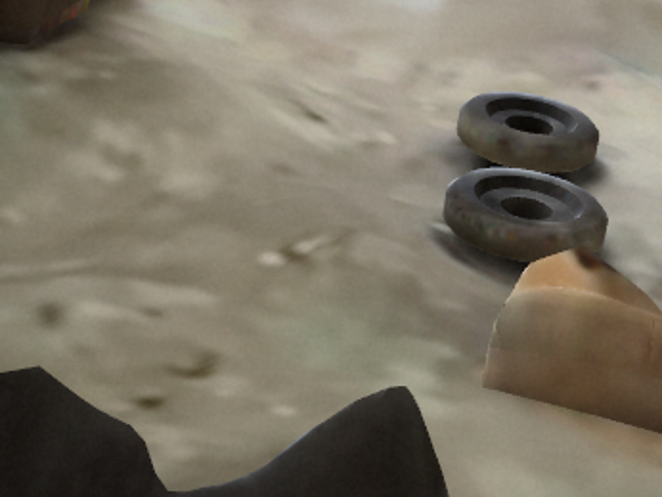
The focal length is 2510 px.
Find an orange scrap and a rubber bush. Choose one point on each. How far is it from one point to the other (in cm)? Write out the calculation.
Orange scrap: at (576, 302), depth: about 38.4 cm
Rubber bush: at (513, 119), depth: about 47.9 cm
Gap across the image: about 3.3 cm
Depth gap = 47.9 - 38.4 = 9.5 cm
Total distance = sqrt(gap across the image^2 + depth gap^2) = sqrt(3.3^2 + 9.5^2) = 10.1 cm
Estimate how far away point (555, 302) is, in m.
0.383
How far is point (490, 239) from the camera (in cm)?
42.7
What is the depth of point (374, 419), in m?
0.303
